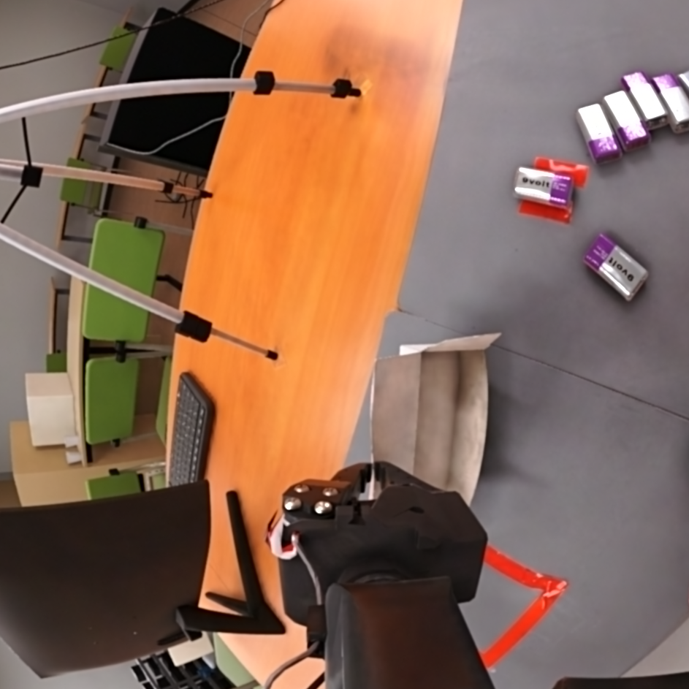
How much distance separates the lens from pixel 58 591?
0.27 metres

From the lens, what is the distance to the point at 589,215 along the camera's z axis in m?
0.22

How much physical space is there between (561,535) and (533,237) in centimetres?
25.1

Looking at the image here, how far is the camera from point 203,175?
1442 millimetres

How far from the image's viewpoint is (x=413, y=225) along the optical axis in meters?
0.33

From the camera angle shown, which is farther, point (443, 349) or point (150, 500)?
point (150, 500)

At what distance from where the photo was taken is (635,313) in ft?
0.67

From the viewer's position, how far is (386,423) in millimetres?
208

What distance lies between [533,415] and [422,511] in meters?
0.20

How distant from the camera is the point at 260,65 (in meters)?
0.48

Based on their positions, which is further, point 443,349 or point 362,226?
point 362,226

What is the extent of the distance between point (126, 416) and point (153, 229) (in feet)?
2.72

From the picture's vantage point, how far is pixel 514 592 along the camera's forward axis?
26.3 cm

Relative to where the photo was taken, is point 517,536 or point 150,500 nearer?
point 517,536

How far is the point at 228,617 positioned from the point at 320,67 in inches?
34.10

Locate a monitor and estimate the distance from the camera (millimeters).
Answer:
[121, 584], 333 millimeters

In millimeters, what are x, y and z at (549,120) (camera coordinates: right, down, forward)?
(175, -182, 227)

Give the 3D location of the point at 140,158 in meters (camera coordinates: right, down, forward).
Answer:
(-0.857, -0.753, 1.193)

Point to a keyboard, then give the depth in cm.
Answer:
[192, 452], 60.3 cm
